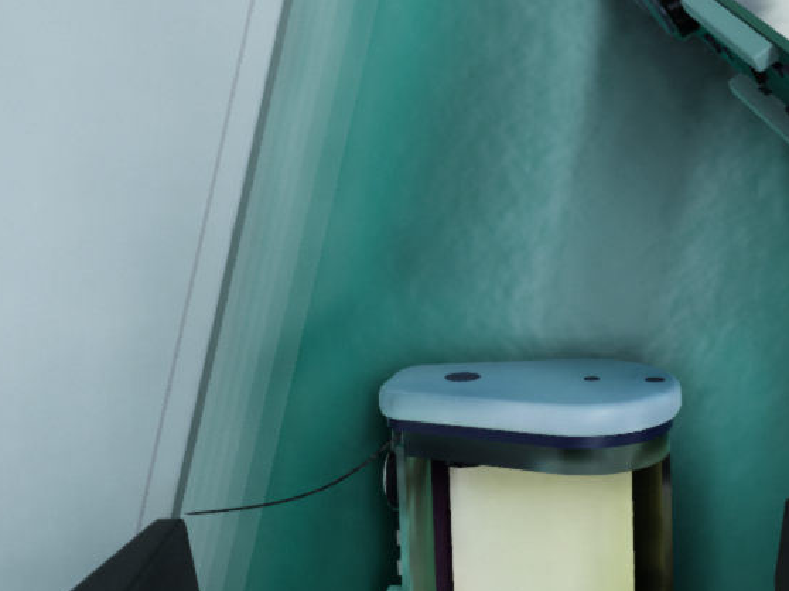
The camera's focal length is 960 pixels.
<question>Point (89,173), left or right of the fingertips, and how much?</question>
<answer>51 mm to the left</answer>
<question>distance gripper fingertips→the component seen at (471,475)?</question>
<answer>~20 mm</answer>
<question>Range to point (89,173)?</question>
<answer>~125 mm</answer>
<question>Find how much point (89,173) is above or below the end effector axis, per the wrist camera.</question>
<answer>29 mm up</answer>
